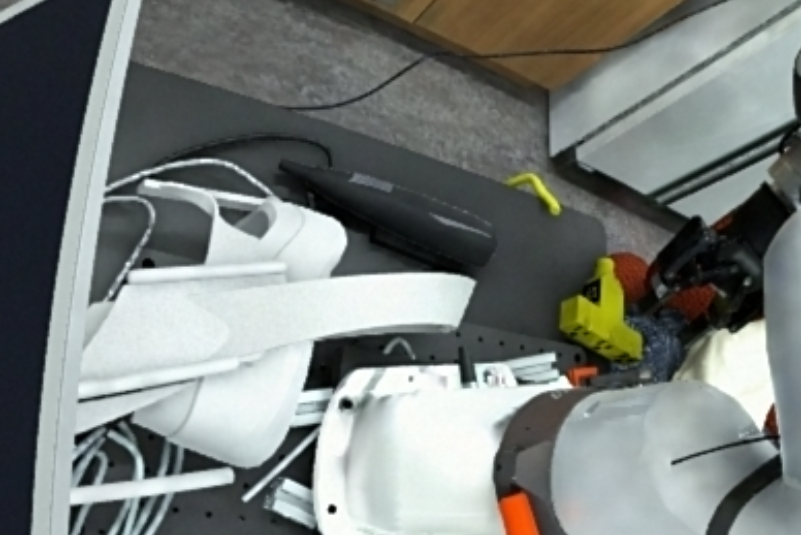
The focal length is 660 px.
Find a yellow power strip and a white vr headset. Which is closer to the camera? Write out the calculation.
Yellow power strip: pixel (591, 327), depth ≈ 60.1 cm
White vr headset: pixel (186, 337), depth ≈ 37.9 cm
Compare the depths: 37.9 < 60.1
Closer to the camera: white vr headset
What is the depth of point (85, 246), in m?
0.165
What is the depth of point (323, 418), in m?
0.475
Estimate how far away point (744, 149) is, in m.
1.410
